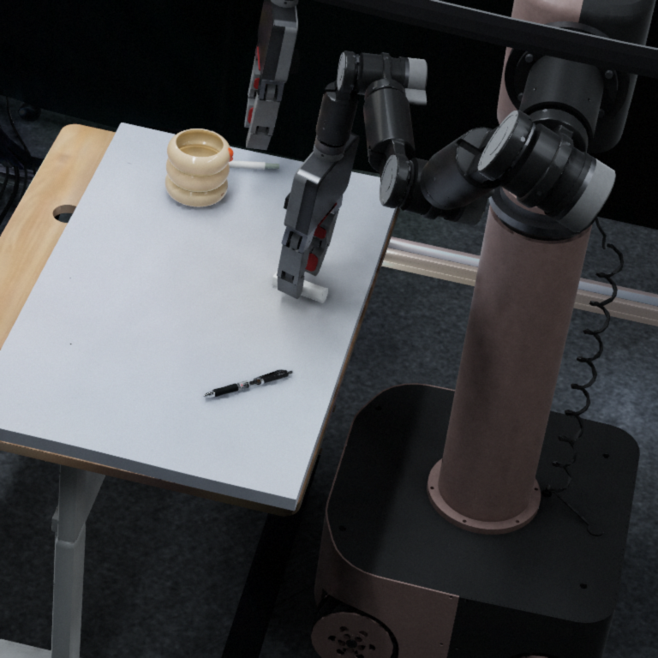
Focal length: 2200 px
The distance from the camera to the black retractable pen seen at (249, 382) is 3.27 meters.
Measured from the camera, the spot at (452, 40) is 4.54 meters away.
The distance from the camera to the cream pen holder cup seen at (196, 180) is 3.56 meters.
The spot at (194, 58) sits 4.56 meters from the camera.
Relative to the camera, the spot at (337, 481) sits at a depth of 3.67 meters.
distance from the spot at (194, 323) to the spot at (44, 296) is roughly 0.24 meters
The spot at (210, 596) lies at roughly 3.78 meters from the camera.
